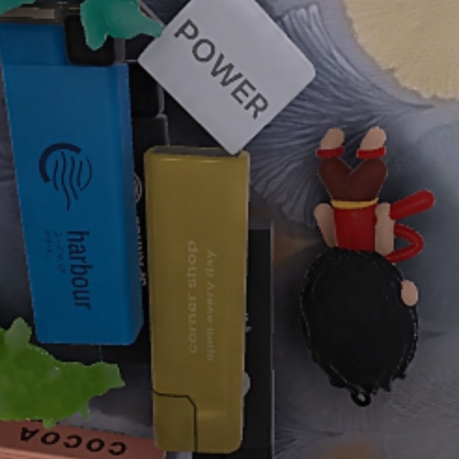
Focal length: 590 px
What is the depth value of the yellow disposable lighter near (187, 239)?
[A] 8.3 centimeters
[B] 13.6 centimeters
[B]

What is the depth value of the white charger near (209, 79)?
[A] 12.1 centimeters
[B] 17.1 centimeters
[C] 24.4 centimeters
[A]

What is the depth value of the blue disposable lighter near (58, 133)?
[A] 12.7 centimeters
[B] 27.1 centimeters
[A]

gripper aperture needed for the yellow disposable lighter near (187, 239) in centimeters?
2.3 centimeters

